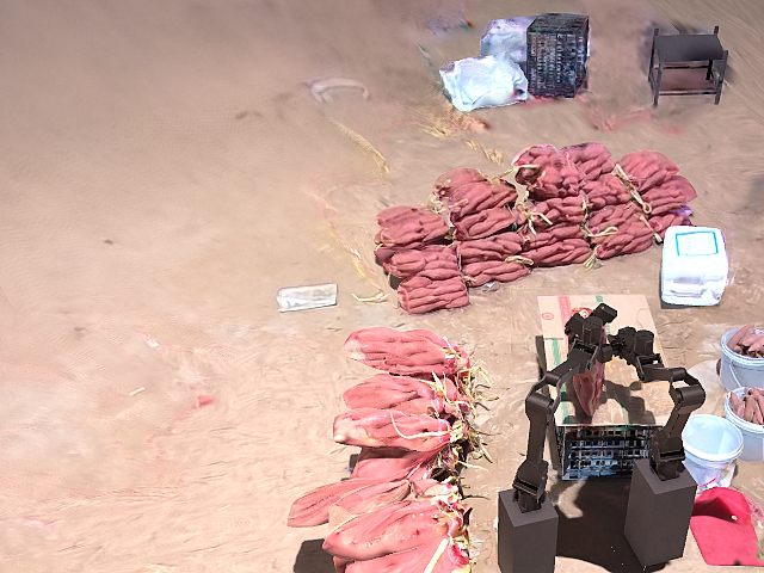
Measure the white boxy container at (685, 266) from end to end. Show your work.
Physical span ≈ 29.8 cm
Edges: (662, 263), (728, 268)
Span in pixels = √((728 − 662)² + (268 − 263)²) = 66 px
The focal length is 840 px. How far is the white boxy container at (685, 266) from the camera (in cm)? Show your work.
Distance from the camera = focal length × physical span / span in pixels = 840 × 29.8 / 66 = 379.3 cm
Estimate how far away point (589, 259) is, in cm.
418.8
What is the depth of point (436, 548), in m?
2.326
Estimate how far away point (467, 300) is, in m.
3.977
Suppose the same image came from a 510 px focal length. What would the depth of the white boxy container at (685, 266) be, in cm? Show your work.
Distance from the camera = focal length × physical span / span in pixels = 510 × 29.8 / 66 = 230.3 cm
